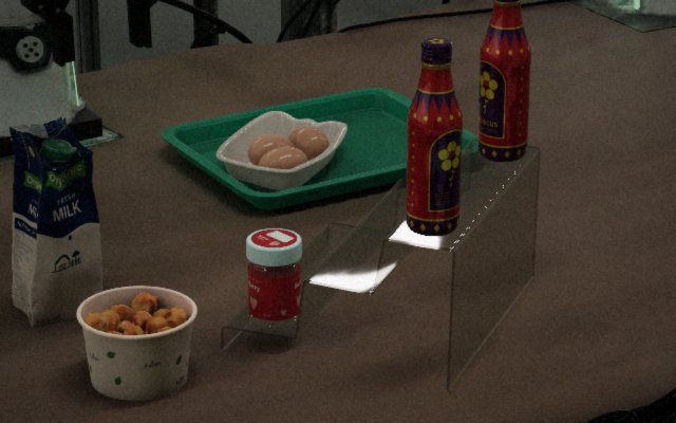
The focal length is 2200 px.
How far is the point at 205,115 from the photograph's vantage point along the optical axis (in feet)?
9.236

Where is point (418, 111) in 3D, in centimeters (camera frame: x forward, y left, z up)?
(203.6, -7.5, 9.2)

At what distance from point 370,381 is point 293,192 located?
1.394 feet

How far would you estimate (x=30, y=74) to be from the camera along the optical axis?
104.70 inches

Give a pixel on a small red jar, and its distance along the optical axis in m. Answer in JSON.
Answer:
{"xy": [273, 305], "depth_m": 2.162}

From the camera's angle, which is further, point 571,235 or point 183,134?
point 183,134

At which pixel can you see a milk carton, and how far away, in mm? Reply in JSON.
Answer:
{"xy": [68, 223], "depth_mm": 2203}

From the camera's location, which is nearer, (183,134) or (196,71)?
(183,134)

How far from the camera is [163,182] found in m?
2.605

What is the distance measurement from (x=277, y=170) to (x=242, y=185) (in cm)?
4.8

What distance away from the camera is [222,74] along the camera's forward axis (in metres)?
2.963

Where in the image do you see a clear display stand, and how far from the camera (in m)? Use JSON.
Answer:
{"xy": [482, 284], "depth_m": 2.162}

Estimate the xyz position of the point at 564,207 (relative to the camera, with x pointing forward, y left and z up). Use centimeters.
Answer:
(253.4, -26.1, 0.4)

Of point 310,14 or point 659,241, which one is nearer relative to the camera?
point 659,241

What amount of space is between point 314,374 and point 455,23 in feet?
3.707

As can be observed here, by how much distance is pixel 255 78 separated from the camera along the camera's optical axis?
294.7 centimetres

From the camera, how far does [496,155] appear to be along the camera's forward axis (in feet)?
7.383

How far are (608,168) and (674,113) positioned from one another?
0.219 m

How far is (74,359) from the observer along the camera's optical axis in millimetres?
2174

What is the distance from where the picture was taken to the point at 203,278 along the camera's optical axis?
2351mm
